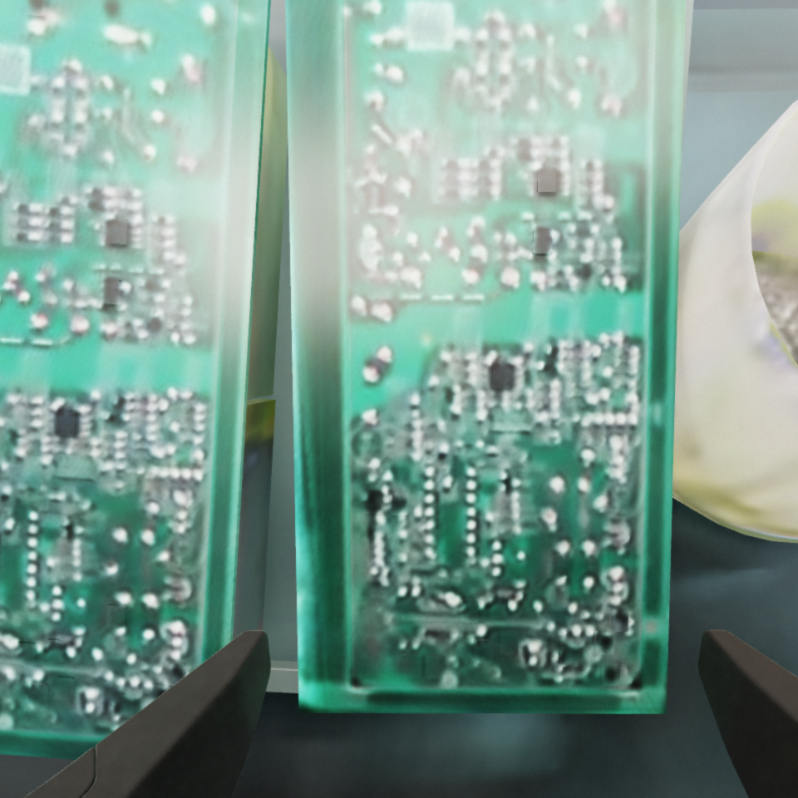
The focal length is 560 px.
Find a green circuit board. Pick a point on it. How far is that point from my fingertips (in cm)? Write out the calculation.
Where the fingertips would meet: pixel (484, 652), depth ≈ 11.3 cm
Green circuit board: pixel (434, 171), depth ≈ 11.9 cm
Forward = object depth - fingertip depth = 11.9 - 11.3 = 0.6 cm
Right of the fingertips ≈ -1.0 cm
Down from the fingertips ≈ -10.0 cm
Distance = sqrt(forward^2 + right^2 + down^2) = sqrt(0.6^2 + (-1.0)^2 + (-10.0)^2) = 10.1 cm
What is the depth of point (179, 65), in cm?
11.8
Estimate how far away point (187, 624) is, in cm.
12.5
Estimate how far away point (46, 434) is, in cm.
12.2
